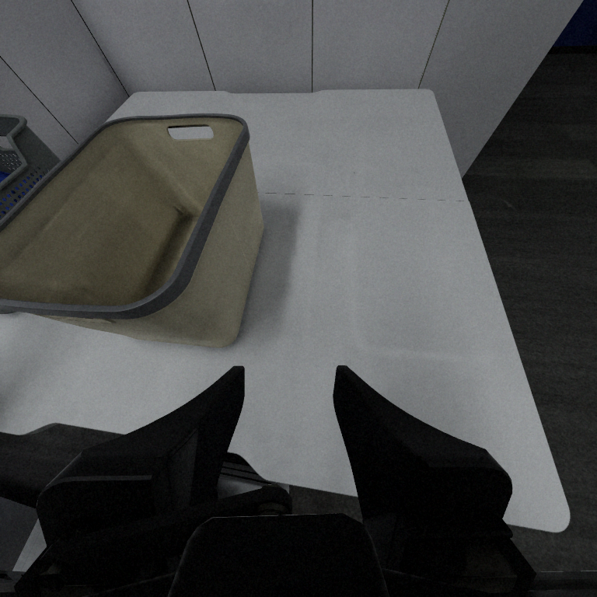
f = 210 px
the beige storage bin at pixel 178,236 vs the point at 333,350 closest: The point at 333,350
camera-to-point at 66,239 distance: 11.9in
distance from camera to the point at 323,403: 13.2in
depth of the point at 28,181: 16.0in
point-to-point distance the point at 323,403–the point at 28,181: 27.4in
range to the point at 303,420: 12.9in
real distance the beige storage bin at pixel 178,236 to the point at 303,420: 19.2in
